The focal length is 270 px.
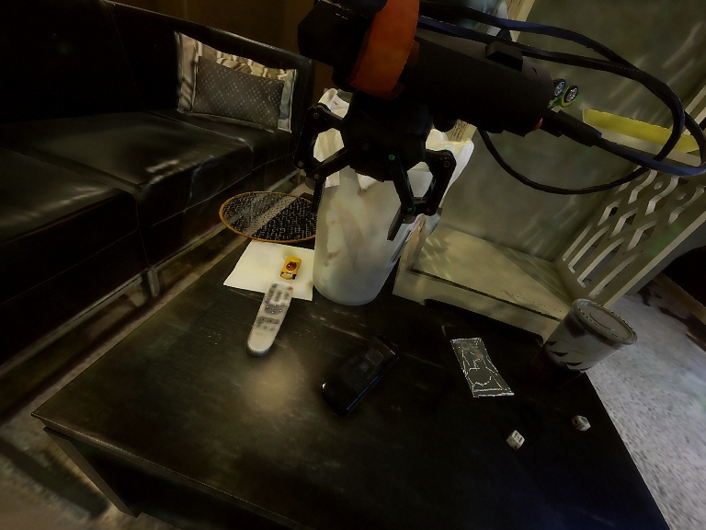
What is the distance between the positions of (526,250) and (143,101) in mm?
1647

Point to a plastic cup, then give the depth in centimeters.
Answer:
[561, 360], 47.6 centimeters

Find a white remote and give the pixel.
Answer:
[280, 296]

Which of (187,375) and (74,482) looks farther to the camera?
(74,482)

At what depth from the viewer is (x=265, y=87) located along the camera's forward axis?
127.4 cm

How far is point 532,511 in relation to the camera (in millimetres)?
346

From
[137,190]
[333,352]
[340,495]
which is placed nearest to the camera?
[340,495]

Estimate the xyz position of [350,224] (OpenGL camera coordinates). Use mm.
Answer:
(-4, 64, -432)

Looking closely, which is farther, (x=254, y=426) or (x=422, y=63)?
(x=254, y=426)

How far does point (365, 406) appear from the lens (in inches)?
15.86

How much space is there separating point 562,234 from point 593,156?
0.611 ft

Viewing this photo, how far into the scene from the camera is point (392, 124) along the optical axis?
0.213 metres

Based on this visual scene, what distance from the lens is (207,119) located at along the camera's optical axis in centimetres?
134.1

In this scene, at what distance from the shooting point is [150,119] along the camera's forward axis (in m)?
1.136

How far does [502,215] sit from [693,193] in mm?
312

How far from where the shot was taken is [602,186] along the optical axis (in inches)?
8.65

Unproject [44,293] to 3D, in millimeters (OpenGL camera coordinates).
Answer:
(-673, -63, -600)

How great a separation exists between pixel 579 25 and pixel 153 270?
1.214 meters

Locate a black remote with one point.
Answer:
(351, 374)

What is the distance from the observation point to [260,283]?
547 mm
